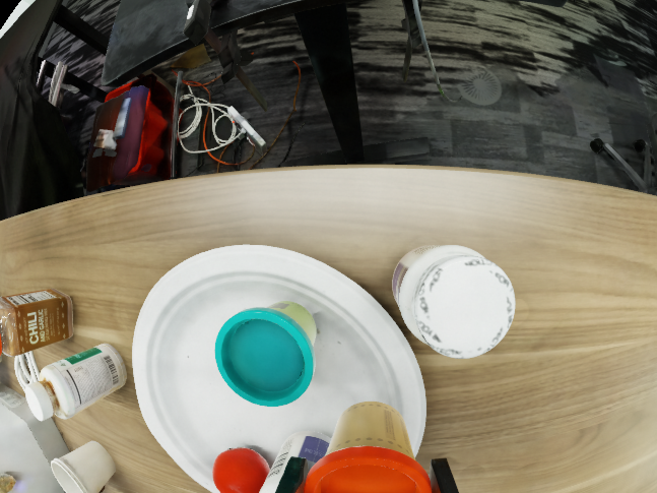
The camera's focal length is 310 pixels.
1. Lateral offset direction of the spice jar near (43, 325) relative to the TCP: left or right?
Left
2. Lateral offset direction of the white paper cup near (91, 456) relative to the TCP: left or right?
Left
3. How far must you still advance to be level with the spice jar near (43, 325) in cm?
~3.8cm
4. How far past the fingertips, in the pointing direction, is the white paper cup near (91, 456) in cm?
~5.4cm
5. In the robot's wrist image, does the tool tip move up or down to aim at the white paper cup near (91, 456)?
Down
